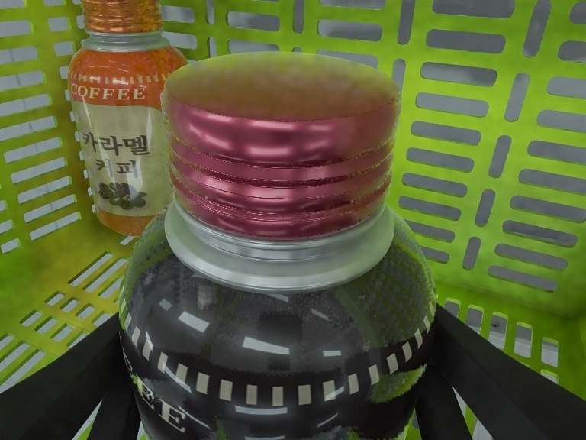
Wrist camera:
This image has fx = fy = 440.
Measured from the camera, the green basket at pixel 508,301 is 23.6 cm away.
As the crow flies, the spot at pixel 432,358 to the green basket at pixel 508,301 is 16.6 cm.
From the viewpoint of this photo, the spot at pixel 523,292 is 23.1 cm away.
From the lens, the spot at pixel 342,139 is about 5.7 cm away.
